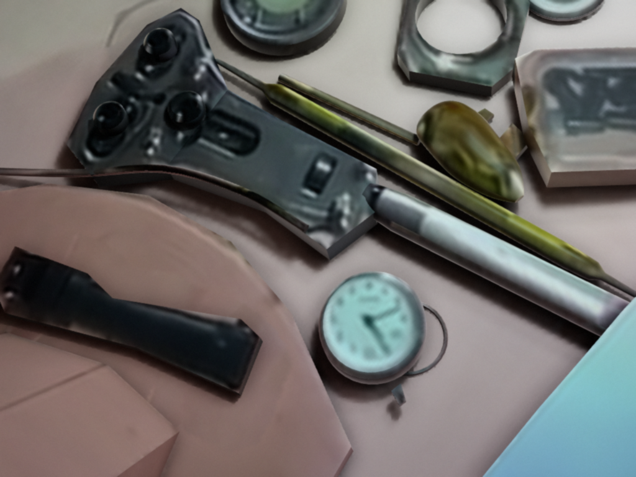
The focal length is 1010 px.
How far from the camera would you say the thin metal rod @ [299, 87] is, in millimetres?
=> 255 mm
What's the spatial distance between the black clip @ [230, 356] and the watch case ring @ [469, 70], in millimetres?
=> 91 mm
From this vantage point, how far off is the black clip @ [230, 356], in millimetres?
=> 222 mm
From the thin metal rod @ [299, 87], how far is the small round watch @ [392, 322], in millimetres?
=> 69 mm
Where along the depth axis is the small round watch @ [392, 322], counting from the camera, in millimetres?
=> 223 mm
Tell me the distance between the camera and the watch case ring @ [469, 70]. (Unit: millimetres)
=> 246 mm
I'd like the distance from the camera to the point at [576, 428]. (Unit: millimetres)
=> 206 mm
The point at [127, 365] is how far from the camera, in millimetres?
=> 228 mm
